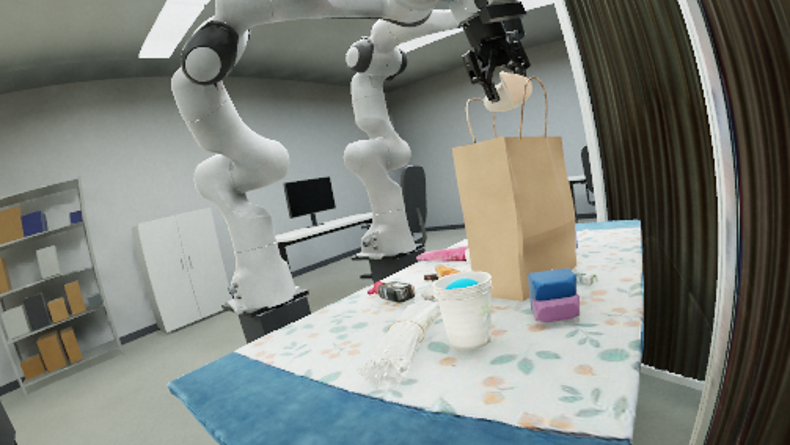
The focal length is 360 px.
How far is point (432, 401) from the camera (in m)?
0.34
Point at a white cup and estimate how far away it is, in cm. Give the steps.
Pixel: (468, 327)
Endpoints: (441, 315), (491, 307)
Size in the image = sqrt((491 - 441)**2 + (315 - 307)**2) = 51 px
Real size ~ 6.2 cm
Distance from the camera = focal length * real size / size in the image = 360 * 6.2 / 51 = 43.8 cm
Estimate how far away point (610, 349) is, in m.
0.35
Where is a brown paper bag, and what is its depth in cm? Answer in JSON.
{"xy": [517, 180], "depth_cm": 54.3}
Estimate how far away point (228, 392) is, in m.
0.40
